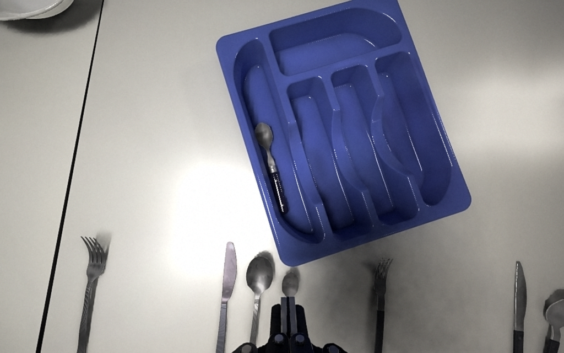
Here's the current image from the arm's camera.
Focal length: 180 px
<question>depth of the teaspoon seen at [265, 137]
(in centimeters)</question>
<answer>28.9 centimeters, roughly.</answer>
<question>Depth estimate for the knife seen at [521, 299], please. (in centimeters)</question>
<answer>Roughly 28.0 centimeters.</answer>
<question>I'd like to know the distance between the blue cutlery tray seen at [326, 80] and the metal spoon seen at [293, 285]. (in centimeters)</question>
<answer>It's about 31.3 centimeters.</answer>
<question>Guess how far the fork seen at [97, 267] is from the lens. (in centimeters)</question>
<answer>About 27.3 centimeters.</answer>
